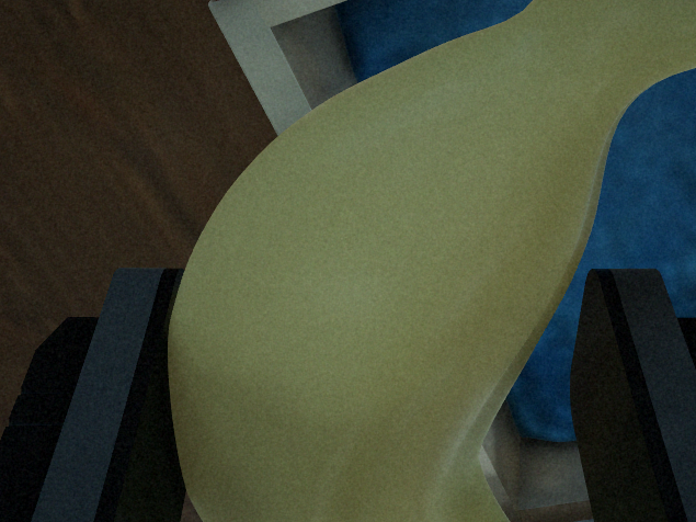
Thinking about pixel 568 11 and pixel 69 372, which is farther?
pixel 69 372

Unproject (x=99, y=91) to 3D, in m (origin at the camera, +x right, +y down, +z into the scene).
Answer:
(-0.059, -0.040, 0.240)

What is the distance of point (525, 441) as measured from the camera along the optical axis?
194mm

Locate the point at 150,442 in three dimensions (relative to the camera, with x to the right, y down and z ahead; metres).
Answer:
(-0.018, 0.017, 0.094)

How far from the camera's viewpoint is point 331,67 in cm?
14.5

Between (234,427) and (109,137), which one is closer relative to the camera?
(234,427)

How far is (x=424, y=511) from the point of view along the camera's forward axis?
10.4cm

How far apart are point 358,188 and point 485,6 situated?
8.1 cm

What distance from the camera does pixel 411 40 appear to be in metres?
0.15

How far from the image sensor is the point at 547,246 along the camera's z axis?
0.268 ft

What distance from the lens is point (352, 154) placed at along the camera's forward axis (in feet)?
0.27

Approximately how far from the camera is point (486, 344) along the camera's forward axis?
3.32 inches

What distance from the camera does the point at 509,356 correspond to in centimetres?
8.8

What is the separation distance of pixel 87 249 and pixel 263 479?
0.609 ft

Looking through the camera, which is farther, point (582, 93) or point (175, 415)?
point (175, 415)

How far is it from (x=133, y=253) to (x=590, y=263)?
5.38 inches
